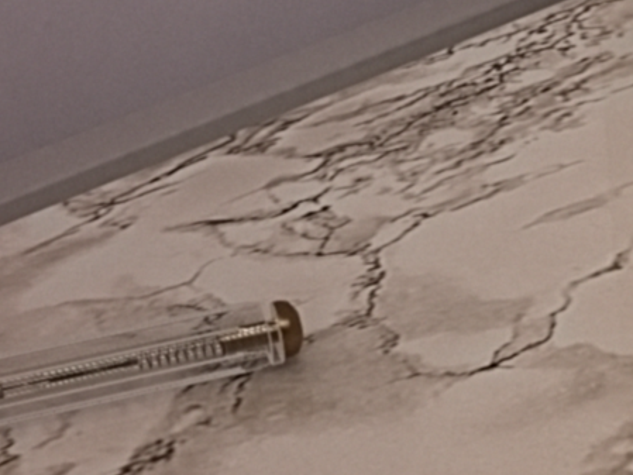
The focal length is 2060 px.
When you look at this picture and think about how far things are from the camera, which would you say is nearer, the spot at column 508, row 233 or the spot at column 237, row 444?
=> The spot at column 237, row 444
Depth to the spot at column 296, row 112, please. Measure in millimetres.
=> 504 mm
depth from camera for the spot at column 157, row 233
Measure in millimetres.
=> 443 mm
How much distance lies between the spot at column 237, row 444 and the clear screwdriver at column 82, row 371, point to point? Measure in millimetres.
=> 32 mm
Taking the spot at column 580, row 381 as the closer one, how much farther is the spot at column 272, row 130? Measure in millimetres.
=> 139 mm
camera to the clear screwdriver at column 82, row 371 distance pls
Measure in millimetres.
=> 362 mm
